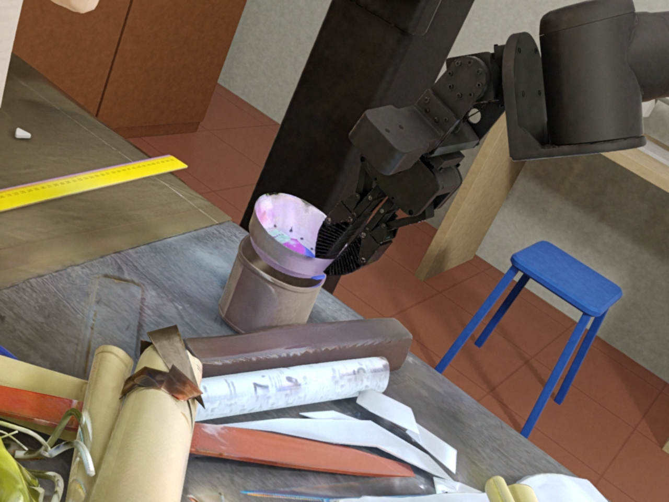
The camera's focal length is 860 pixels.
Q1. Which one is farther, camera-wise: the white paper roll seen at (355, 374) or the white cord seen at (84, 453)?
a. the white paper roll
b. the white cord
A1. a.

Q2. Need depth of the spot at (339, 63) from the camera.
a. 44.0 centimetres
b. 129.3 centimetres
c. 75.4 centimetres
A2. b.

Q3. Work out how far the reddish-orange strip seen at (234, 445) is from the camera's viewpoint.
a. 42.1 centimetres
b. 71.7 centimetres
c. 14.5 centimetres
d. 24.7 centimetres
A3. b.

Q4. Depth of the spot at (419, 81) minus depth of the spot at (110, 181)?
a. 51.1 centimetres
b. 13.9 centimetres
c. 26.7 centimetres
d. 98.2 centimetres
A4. c.

